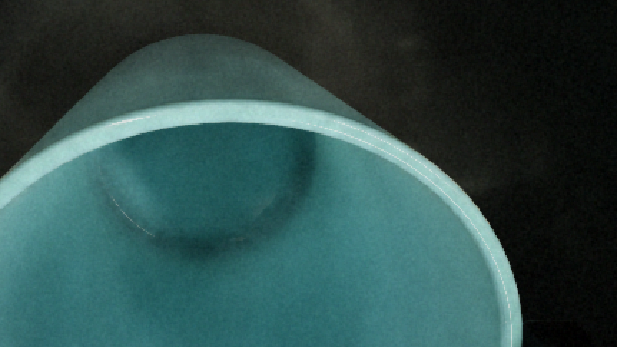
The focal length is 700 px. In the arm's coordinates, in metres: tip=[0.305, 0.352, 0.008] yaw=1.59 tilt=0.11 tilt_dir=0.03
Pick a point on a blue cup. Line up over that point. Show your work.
Blue cup: pixel (251, 309)
Spot straight below the gripper: (205, 161)
Gap right in the image ≈ 0.010 m
Gap up in the image ≈ -0.024 m
Image right, in the arm's axes = (cos(yaw), sin(yaw)) = (cos(1.59), sin(1.59)) = (-0.019, 1.000)
Image up, in the arm's axes = (-sin(yaw), cos(yaw)) = (-1.000, -0.019)
Move = gap right × image right + gap up × image up = 0.010 × (-0.019, 1.000) + (-0.024) × (-1.000, -0.019) = (0.024, 0.010) m
New position = tip + move = (0.305, 0.352) + (0.024, 0.010) = (0.329, 0.362) m
Length of the move = √(0.024² + 0.010²) = 0.026 m
Lined up already (within 0.02 m)? 0.026 ≥ 0.02, so no
